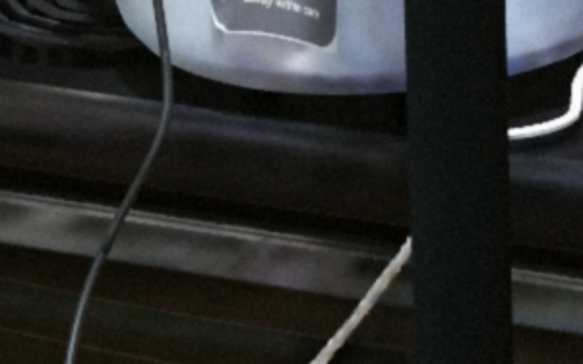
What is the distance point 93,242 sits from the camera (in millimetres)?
2253

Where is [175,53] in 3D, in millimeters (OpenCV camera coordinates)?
(-58, -64, 2222)

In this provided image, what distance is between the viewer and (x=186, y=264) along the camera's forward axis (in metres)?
2.23

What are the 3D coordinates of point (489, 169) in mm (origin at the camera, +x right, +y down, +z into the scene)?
(64, -4, 1457)

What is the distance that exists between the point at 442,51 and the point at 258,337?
2.412ft

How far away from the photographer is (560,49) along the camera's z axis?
2.22m

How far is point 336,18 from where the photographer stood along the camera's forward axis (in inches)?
85.44

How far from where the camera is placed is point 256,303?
87.59 inches

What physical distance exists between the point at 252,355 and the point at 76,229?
5.57 inches

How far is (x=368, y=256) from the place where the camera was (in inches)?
86.03

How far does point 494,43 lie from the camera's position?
144.4cm

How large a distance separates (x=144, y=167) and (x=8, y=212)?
485mm

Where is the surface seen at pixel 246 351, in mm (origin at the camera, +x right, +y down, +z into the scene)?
(-22, 82, 2165)

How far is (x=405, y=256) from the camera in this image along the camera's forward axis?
6.953 ft

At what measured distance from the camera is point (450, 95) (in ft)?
4.74
